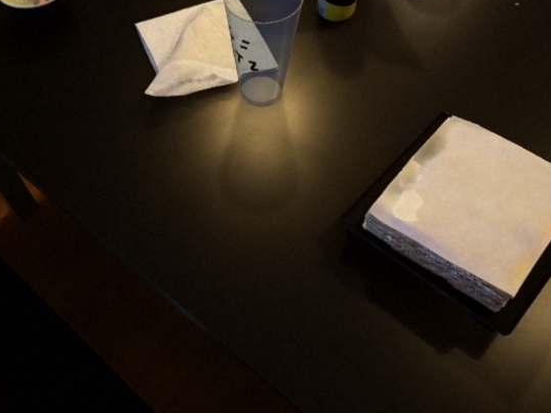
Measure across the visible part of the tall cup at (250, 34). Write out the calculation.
Actual span ≈ 8.0 cm
Edges: (228, 29), (292, 44)
Span in pixels = √((292 − 228)² + (44 − 29)²) = 66 px
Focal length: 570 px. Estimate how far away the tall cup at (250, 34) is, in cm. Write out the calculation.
Depth = focal length × actual span / span in pixels = 570 × 8.0 / 66 = 69.1 cm
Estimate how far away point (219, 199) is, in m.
0.71
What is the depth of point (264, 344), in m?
0.62
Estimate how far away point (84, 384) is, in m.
0.87
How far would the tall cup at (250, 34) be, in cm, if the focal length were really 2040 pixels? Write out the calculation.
Depth = focal length × actual span / span in pixels = 2040 × 8.0 / 66 = 247.3 cm
